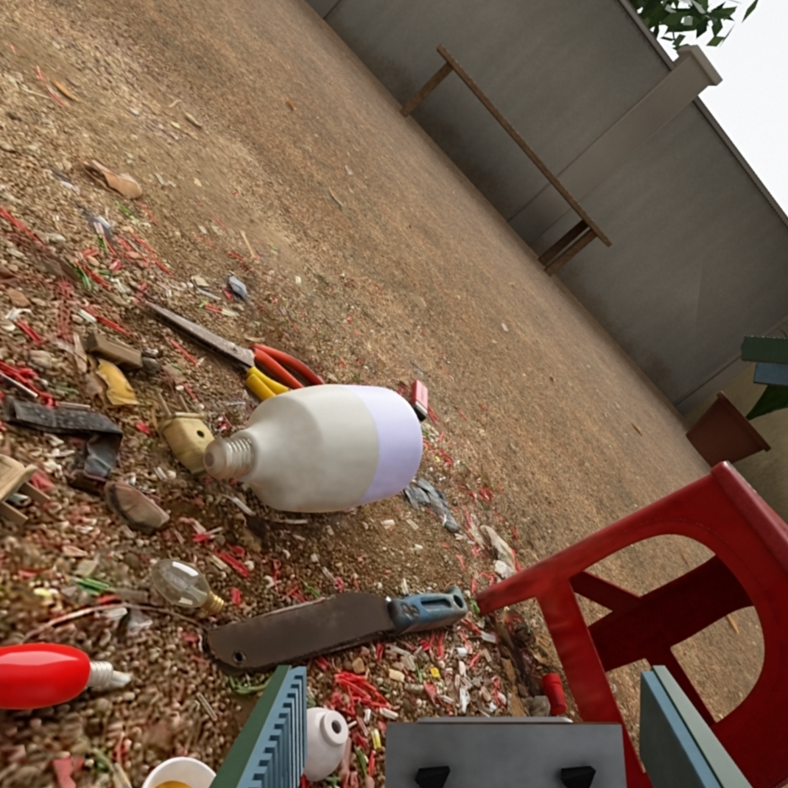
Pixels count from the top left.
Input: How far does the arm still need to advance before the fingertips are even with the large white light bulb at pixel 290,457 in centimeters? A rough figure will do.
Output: Depth-wise, along the approach, the large white light bulb at pixel 290,457 lies in front of the fingers by 28 centimetres.
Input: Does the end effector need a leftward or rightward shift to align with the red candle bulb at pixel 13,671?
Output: With respect to the fingers, the red candle bulb at pixel 13,671 is located on the left.
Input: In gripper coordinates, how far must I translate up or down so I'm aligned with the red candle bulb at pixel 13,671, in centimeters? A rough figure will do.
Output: The TCP, moving up or down in the gripper frame to center on the red candle bulb at pixel 13,671, needs to go 3 centimetres down.
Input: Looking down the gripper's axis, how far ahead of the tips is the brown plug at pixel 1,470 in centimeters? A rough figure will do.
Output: The axial distance from the jaws to the brown plug at pixel 1,470 is 15 centimetres.
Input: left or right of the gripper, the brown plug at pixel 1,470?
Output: To bring the tool in line with the brown plug at pixel 1,470, nudge it left.
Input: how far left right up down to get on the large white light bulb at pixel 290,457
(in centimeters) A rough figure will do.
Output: Relative to where the gripper currently aims, the large white light bulb at pixel 290,457 lies 11 centimetres to the left and 1 centimetre up.
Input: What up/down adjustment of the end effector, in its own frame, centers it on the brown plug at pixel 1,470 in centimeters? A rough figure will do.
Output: On the wrist cam picture, the brown plug at pixel 1,470 is away from where the fingers aim, vertically, by 3 centimetres up.
